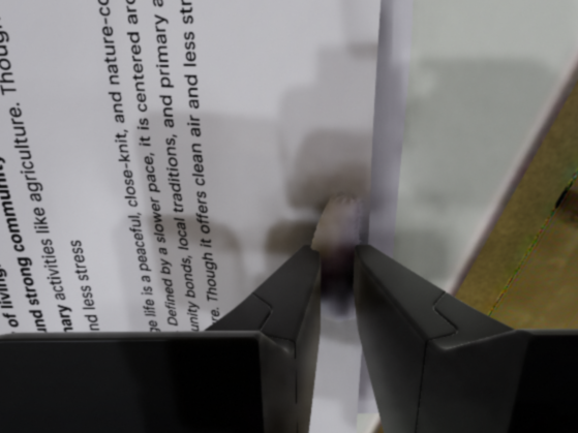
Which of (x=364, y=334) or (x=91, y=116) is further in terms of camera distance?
(x=91, y=116)

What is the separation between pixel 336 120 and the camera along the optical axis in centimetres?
10.8

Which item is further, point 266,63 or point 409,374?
point 266,63

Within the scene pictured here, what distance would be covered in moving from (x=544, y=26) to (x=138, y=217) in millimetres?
134

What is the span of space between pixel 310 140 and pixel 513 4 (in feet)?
0.236

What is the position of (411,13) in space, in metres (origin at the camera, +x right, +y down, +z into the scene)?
(0.034, -0.056, 0.123)

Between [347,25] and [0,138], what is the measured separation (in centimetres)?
10.7

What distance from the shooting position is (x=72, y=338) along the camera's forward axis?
39 mm

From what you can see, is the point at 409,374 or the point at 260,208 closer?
the point at 409,374

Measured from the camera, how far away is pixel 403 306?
72mm

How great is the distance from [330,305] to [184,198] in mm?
55

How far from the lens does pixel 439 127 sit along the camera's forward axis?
13.8 cm

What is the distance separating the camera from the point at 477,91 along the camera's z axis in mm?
133

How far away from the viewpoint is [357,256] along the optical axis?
4.04 inches

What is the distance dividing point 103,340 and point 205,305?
4.34 inches

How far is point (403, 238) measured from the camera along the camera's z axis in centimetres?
15.2

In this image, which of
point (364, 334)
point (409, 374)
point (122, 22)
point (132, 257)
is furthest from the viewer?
point (132, 257)

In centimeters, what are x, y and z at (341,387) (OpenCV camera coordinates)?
(1.7, 5.3, 13.8)

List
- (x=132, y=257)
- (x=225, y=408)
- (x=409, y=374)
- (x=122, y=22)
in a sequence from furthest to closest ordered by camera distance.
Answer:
(x=132, y=257) > (x=122, y=22) > (x=409, y=374) > (x=225, y=408)

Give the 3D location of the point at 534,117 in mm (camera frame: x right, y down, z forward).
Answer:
(76, -31, 136)

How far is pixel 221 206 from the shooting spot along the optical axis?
0.423ft

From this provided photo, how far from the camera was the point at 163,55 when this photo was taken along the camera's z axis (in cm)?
12.0
